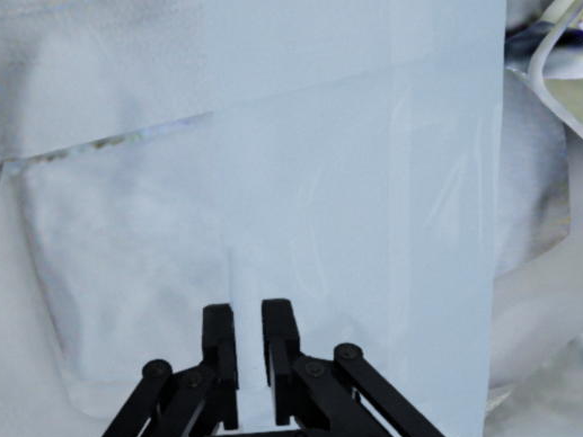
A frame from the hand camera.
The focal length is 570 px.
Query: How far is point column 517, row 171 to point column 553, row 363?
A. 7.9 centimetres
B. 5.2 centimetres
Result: A
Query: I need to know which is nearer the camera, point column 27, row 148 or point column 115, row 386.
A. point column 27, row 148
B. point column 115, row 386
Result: A
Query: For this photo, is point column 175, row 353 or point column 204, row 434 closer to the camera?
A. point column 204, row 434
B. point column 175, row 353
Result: A
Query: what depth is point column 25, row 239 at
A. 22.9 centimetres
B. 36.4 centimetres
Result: A
